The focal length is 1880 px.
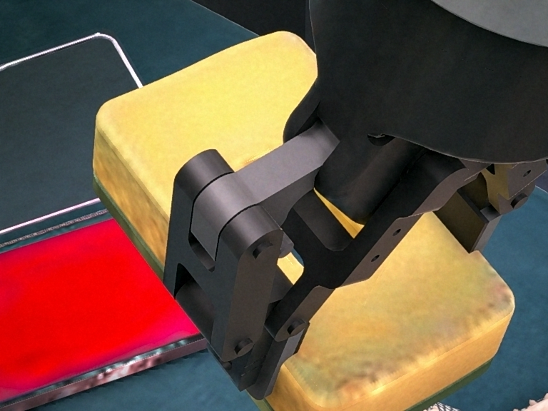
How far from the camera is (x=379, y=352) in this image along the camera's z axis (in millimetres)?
485

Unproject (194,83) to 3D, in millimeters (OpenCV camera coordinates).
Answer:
(-22, -34, 522)

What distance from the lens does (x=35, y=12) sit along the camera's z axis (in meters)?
0.87

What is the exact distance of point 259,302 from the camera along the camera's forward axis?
0.43 metres

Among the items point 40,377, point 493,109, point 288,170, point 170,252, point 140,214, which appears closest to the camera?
point 493,109

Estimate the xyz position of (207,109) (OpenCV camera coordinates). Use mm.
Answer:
(-18, -26, 517)

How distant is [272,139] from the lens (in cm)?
51.6

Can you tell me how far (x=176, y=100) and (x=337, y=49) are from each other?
5.11 inches

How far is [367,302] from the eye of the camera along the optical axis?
0.49m

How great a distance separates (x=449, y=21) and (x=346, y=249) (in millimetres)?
89

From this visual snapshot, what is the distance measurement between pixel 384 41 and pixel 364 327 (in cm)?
12.7

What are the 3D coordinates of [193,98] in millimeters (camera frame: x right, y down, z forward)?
(-22, -30, 519)

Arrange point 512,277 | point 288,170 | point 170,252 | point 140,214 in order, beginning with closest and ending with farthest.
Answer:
point 288,170 → point 170,252 → point 140,214 → point 512,277

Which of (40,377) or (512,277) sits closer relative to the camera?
(40,377)

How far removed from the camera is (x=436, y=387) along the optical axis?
19.91 inches

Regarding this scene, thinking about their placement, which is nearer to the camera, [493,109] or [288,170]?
[493,109]

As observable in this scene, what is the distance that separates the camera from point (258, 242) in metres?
0.40

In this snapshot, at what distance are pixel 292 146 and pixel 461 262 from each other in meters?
0.11

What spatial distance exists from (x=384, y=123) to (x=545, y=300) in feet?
1.17

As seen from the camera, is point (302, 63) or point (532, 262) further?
point (532, 262)

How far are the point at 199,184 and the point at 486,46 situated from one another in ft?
0.24

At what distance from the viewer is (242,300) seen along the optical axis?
42.1cm

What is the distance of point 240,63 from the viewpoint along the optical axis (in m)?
0.53
